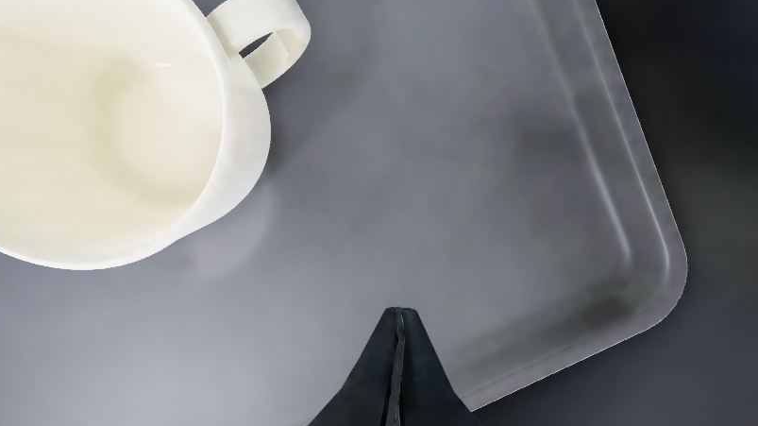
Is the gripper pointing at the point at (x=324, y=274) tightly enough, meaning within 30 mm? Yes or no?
no
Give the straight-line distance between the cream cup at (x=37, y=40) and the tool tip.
155 mm
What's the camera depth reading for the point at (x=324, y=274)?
195 mm
